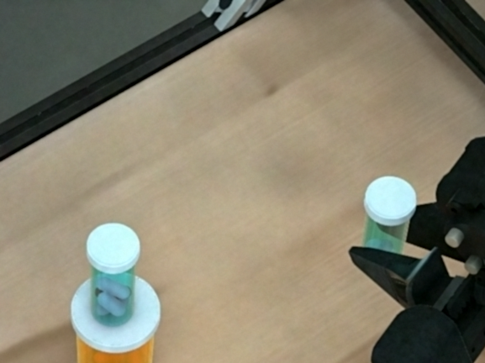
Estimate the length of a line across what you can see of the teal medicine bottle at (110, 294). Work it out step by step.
Actual size ≈ 2.2 cm
Endpoints: (90, 294), (134, 294)
Size in pixels = 134 − 90 = 44 px
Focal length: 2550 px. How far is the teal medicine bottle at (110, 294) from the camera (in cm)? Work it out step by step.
Depth = focal length × actual size ÷ size in pixels = 2550 × 2.2 ÷ 44 = 127.5 cm
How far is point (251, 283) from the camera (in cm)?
141.4
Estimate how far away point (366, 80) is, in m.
1.497
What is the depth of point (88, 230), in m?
1.420
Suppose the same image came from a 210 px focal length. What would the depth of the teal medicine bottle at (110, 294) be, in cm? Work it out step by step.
Depth = focal length × actual size ÷ size in pixels = 210 × 2.2 ÷ 44 = 10.5 cm
